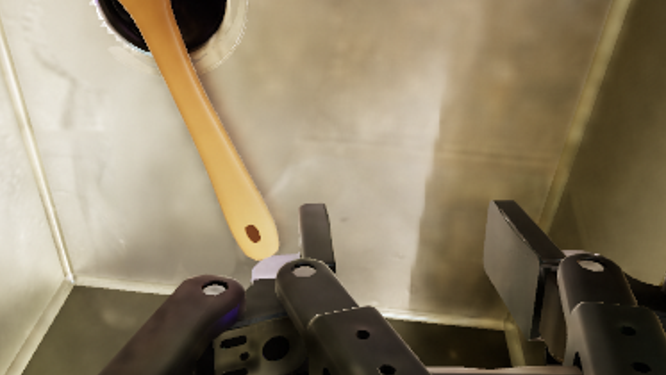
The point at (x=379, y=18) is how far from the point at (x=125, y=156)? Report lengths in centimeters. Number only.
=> 21.3
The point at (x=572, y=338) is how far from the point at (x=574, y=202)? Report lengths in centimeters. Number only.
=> 30.5
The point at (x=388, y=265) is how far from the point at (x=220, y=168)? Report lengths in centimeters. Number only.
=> 15.6
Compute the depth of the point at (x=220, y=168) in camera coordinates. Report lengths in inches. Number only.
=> 16.4
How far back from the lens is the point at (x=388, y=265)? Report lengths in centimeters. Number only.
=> 47.0
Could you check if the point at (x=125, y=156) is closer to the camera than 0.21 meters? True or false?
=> false
